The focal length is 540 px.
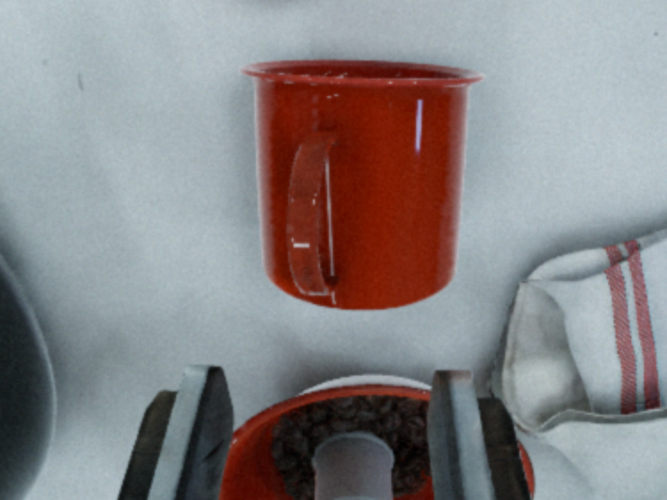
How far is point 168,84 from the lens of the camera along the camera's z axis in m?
0.243

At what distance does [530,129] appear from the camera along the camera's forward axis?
0.240 metres

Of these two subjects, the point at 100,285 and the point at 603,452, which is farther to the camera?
the point at 100,285

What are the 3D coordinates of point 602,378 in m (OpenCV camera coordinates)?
(0.130, 0.068, 0.241)

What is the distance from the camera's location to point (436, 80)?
15.7cm

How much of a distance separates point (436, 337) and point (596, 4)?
18.7cm

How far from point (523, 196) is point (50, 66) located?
0.250m

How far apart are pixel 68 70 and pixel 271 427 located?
0.215 meters

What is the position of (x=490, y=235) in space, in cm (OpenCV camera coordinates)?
(7.7, -0.6, 25.9)

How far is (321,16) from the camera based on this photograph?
0.228 meters

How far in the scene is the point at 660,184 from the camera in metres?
0.245

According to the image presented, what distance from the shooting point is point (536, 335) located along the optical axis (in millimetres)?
267

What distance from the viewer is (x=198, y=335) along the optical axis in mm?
289

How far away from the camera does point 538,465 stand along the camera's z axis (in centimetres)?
31.0

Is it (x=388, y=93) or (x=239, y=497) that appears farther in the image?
(x=239, y=497)

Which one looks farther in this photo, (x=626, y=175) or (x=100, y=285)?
(x=100, y=285)

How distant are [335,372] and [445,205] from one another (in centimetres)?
14.0
